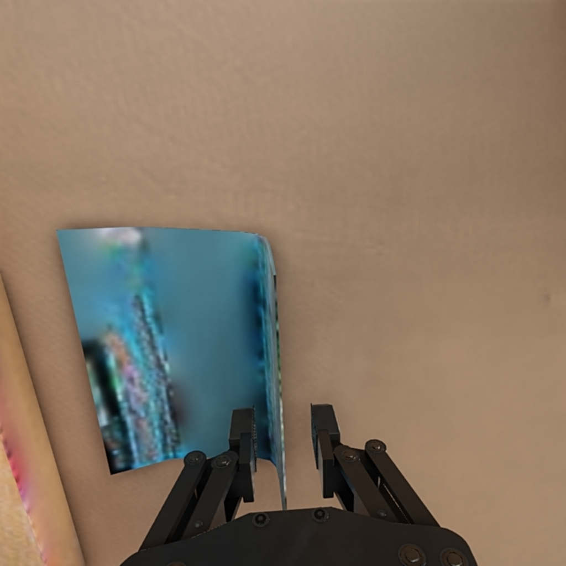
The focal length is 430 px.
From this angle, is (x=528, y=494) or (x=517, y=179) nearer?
(x=517, y=179)

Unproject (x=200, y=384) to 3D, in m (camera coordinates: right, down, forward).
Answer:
(-0.037, 0.046, 0.194)

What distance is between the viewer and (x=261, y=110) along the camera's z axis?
0.155 meters

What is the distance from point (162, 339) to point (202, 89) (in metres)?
0.101

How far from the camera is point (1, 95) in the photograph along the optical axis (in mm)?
147

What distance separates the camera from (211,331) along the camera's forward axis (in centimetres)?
18.5

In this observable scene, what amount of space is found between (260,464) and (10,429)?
11.2 cm

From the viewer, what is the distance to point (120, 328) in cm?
17.5

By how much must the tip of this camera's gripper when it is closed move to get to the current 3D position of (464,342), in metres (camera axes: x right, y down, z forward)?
(0.084, -0.027, 0.023)

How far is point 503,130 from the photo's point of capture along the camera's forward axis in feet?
0.542

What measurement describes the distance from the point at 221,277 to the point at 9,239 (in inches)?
3.23

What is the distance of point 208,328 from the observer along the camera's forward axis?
0.603 feet

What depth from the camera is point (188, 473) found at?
0.457 ft

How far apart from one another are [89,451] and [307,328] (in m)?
0.120

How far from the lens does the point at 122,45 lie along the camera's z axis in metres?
0.144

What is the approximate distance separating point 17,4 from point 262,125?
0.086 metres

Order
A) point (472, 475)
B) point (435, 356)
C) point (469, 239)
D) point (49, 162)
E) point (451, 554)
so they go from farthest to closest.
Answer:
point (472, 475)
point (435, 356)
point (469, 239)
point (49, 162)
point (451, 554)

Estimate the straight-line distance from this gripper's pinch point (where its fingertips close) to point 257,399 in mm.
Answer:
25

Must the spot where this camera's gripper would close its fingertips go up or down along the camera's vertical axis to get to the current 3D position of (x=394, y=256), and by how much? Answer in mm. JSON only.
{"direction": "up", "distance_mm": 66}

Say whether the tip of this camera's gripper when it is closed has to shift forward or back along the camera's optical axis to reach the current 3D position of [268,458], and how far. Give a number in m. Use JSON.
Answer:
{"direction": "forward", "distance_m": 0.034}

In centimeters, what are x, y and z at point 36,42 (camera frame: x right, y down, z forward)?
(-8.2, -7.9, 14.2)

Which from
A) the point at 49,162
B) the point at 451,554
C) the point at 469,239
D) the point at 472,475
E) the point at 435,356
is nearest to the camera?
the point at 451,554

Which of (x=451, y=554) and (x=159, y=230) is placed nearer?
(x=451, y=554)

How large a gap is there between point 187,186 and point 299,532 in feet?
0.398

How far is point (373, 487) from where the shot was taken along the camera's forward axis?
132 millimetres

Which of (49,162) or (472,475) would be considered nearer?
(49,162)

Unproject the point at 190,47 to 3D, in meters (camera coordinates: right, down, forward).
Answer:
(-0.031, -0.080, 0.146)
